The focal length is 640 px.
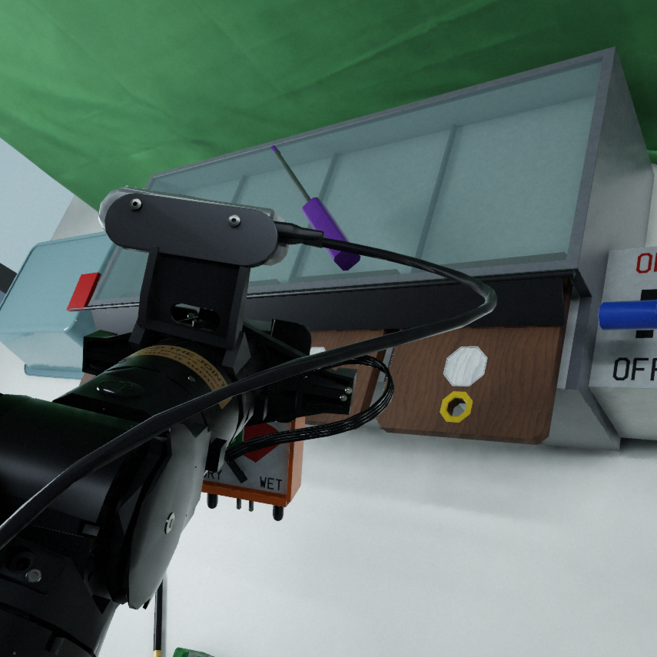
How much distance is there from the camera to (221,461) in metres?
0.241

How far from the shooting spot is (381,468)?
0.576 metres

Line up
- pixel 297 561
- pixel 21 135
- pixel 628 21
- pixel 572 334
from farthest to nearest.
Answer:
pixel 21 135 > pixel 297 561 > pixel 628 21 > pixel 572 334

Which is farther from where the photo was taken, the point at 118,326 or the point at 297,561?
the point at 118,326

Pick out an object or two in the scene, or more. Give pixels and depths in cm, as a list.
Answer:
- chopstick [159, 624]: 62.3 cm

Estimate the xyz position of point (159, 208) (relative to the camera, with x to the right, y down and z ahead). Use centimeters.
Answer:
(-7.5, -5.3, 28.4)

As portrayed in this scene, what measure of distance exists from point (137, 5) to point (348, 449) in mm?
483

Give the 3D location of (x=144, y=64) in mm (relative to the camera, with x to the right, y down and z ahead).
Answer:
(-204, -292, 718)

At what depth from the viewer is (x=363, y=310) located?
49.7 cm

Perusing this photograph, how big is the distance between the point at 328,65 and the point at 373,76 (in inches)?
1.82

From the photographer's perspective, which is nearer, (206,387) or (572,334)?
(206,387)

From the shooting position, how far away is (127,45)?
0.699 m

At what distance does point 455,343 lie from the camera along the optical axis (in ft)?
1.473

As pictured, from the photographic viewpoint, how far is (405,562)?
0.519 meters

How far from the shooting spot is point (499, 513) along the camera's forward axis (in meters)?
0.496

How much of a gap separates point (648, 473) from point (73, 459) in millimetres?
413

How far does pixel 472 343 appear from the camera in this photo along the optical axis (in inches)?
17.38

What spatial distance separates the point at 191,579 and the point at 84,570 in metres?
0.519
